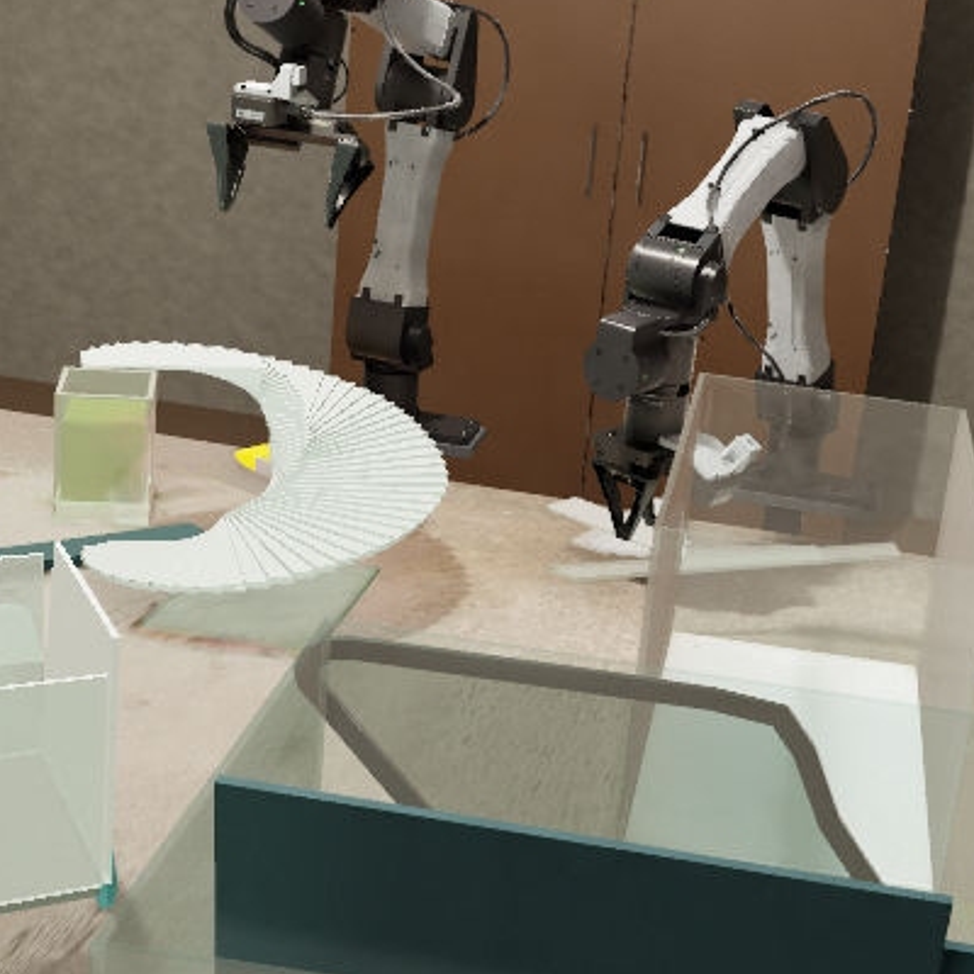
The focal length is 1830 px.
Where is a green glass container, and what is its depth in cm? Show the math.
Position in the image: (103, 473)
Edge pixels: (54, 446), (155, 446)
Span in the image = 155 - 54 = 101 px
True span ≈ 8.8 cm
Depth = focal length * true span / span in the image = 1830 * 8.8 / 101 = 159.4 cm
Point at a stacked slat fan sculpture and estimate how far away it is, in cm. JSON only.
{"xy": [254, 561], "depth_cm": 151.0}
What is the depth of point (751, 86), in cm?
351.1
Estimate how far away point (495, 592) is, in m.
1.673
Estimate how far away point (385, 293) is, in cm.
198.9
